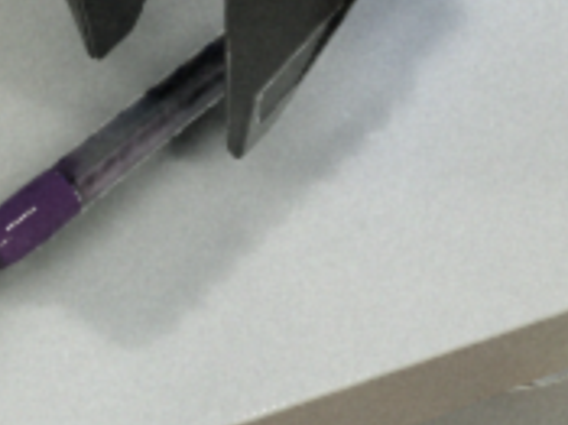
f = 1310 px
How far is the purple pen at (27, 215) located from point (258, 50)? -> Somewhere around 58 mm.
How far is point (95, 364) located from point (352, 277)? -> Somewhere around 56 mm.
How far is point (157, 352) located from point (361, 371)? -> Somewhere around 40 mm.
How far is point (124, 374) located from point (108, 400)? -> Somewhere around 6 mm.
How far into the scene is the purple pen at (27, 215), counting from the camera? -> Roughly 254 mm from the viewpoint.
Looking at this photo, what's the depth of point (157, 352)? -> 252 mm.
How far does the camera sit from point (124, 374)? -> Maybe 248 mm.
